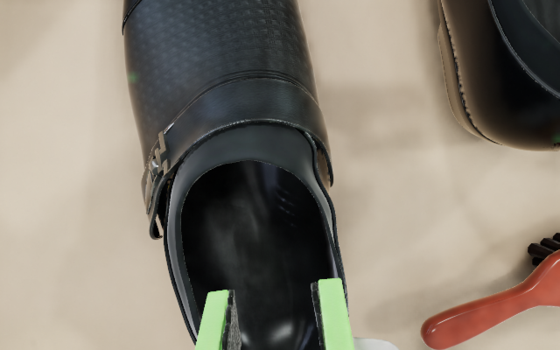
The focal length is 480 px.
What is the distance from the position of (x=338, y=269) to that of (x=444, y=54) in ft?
0.457

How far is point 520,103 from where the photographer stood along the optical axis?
19.9 cm

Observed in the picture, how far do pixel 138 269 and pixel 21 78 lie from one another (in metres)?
0.124

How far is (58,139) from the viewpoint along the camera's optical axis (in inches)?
10.51

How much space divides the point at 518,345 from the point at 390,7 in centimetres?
21.4

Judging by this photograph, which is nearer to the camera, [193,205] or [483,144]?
[193,205]

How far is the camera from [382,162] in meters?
0.275

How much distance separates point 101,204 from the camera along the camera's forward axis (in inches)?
10.67

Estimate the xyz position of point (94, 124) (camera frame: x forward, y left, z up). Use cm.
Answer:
(26.7, 10.4, 2.8)

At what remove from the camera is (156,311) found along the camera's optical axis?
0.911 ft

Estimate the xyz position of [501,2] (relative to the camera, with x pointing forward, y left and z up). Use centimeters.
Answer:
(18.7, -8.7, 6.8)

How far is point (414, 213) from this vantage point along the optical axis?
27.8 cm

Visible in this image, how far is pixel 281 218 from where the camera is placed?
24.0 cm

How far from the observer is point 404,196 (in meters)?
0.277

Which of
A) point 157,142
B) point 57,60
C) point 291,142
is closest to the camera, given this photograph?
point 291,142

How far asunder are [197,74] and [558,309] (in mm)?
252

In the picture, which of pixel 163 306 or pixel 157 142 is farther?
pixel 163 306
